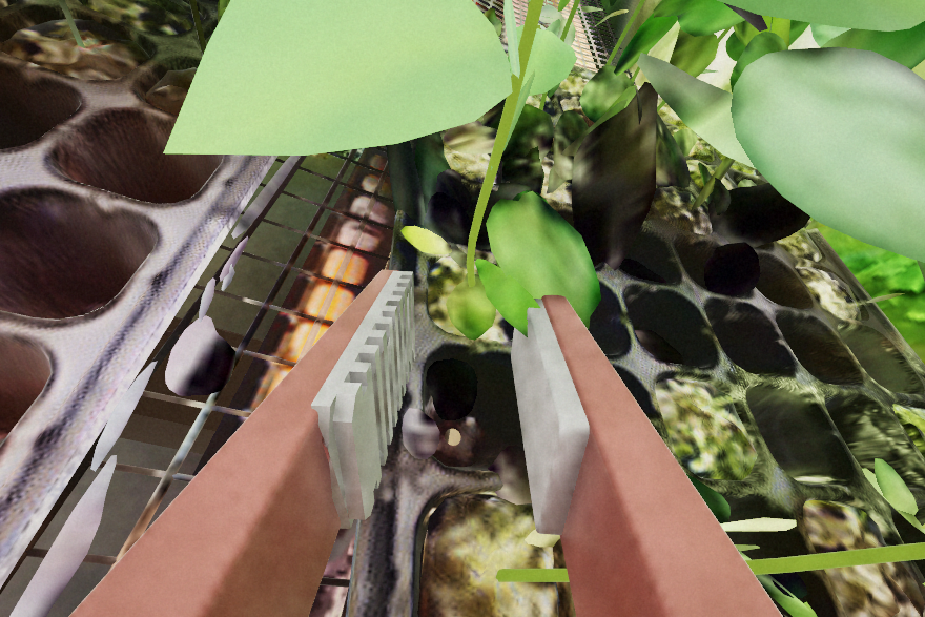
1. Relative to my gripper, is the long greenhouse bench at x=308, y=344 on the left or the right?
Left, judging by the image.
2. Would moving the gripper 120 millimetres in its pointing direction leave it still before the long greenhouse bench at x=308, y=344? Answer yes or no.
No.
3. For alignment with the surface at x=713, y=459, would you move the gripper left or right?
It's right for the surface at x=713, y=459.
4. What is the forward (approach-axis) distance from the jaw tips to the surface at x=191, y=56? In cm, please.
About 10.6 centimetres, forward only.
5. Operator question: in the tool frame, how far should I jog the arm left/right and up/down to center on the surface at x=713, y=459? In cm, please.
Move 8.3 centimetres to the right and 6.2 centimetres down.
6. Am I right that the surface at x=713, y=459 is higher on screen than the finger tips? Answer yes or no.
No.
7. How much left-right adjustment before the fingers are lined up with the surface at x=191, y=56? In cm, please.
That's 11.5 centimetres to the left.
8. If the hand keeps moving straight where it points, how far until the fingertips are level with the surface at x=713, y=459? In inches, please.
0.8 inches in the pointing direction.
